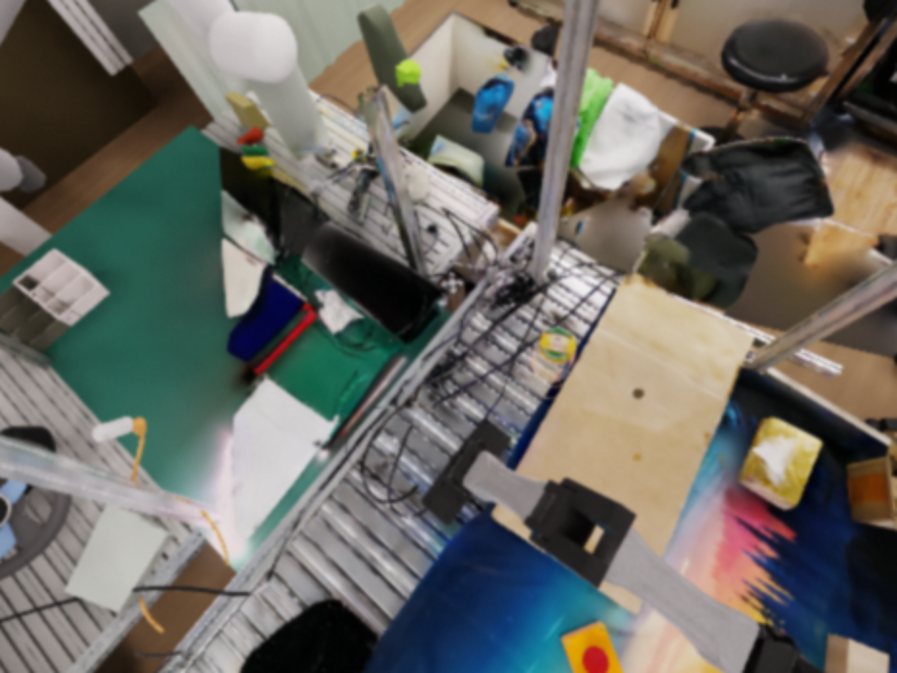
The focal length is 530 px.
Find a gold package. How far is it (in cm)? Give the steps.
Pixel: (788, 456)
Edges: (765, 497), (794, 426)
Apparent size = √((794 − 765)² + (497 − 426)²) = 77 px
True size ≈ 14.0 cm
Depth = focal length × true size ÷ apparent size = 530 × 14.0 ÷ 77 = 96.4 cm
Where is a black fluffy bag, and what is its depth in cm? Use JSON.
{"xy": [321, 654], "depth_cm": 86.6}
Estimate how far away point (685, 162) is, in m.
1.343
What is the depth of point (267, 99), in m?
1.230
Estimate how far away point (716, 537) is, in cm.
96.2
